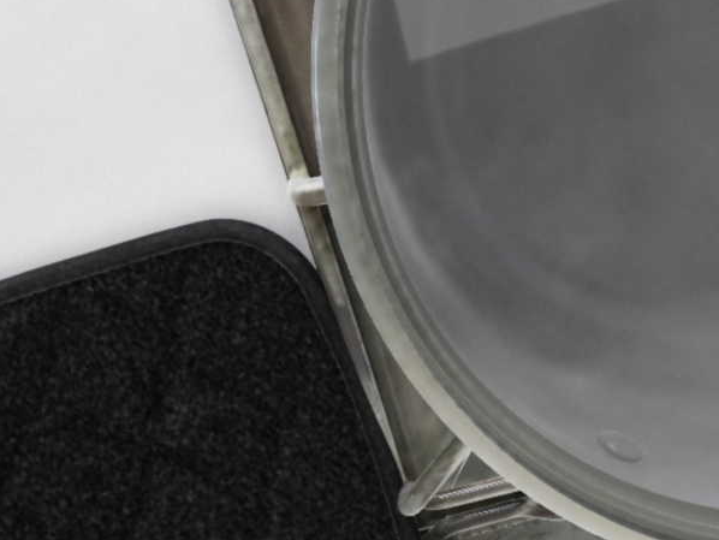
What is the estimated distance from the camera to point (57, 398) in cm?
31.4

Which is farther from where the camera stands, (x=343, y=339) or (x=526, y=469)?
(x=343, y=339)

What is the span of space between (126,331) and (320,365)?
5.7 cm

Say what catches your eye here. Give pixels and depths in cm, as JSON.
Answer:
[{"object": "grate", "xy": [440, 468], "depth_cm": 27.7}]

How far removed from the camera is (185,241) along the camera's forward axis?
30.1cm

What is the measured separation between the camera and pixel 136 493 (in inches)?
12.60

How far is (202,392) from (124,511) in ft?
0.154

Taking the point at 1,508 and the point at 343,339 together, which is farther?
the point at 1,508

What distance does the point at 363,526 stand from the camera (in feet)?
1.031

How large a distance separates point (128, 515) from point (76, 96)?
0.414 ft

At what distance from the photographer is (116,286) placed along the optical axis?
0.305 meters

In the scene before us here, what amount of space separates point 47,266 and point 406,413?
0.373ft

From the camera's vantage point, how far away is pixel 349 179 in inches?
6.34

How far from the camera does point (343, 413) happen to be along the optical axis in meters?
0.307

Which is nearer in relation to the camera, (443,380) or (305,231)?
(443,380)

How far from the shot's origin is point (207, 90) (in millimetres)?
294

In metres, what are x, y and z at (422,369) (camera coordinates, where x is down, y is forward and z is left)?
(0.016, 0.167, -0.010)

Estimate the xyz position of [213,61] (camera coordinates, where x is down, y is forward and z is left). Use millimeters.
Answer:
(-58, 292, 40)
